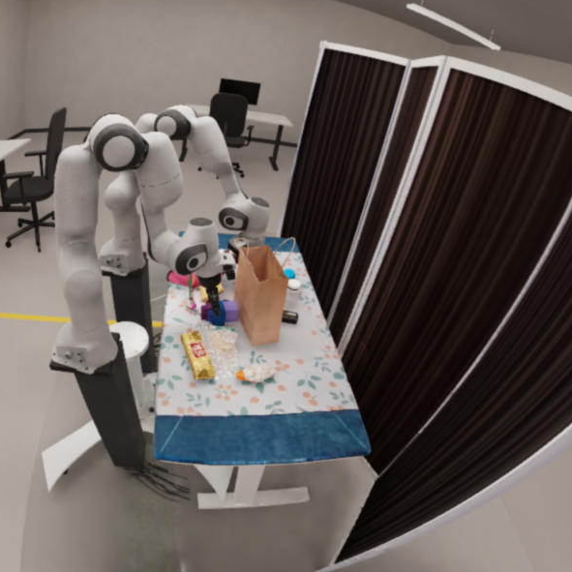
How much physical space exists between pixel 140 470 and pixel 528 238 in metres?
1.709

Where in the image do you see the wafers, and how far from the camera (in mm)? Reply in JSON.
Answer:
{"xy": [207, 370], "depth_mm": 999}

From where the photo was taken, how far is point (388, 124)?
1467 millimetres

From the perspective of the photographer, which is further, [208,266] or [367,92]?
[367,92]

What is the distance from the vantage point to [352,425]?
0.983m

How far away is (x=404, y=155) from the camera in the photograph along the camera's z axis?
46.31 inches

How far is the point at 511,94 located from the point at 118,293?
1571 millimetres

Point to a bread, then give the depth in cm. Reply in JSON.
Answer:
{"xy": [221, 343], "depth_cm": 109.0}

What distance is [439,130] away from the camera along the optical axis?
3.053ft

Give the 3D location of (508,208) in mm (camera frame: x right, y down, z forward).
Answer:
(590, -209, 791)

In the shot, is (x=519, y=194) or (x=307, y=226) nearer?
(x=519, y=194)

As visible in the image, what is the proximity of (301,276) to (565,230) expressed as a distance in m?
1.112

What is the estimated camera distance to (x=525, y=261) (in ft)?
2.540

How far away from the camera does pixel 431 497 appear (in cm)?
68.8

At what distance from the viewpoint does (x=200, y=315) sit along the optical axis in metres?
1.218

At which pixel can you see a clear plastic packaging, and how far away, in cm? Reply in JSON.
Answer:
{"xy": [206, 325], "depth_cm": 115.8}

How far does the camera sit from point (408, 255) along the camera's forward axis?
113.6 cm

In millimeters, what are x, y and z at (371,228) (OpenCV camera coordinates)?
(379, -256, 1524)

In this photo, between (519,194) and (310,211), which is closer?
(519,194)

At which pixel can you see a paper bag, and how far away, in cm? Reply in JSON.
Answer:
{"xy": [260, 316], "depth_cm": 112.0}

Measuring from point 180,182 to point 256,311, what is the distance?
0.469 metres
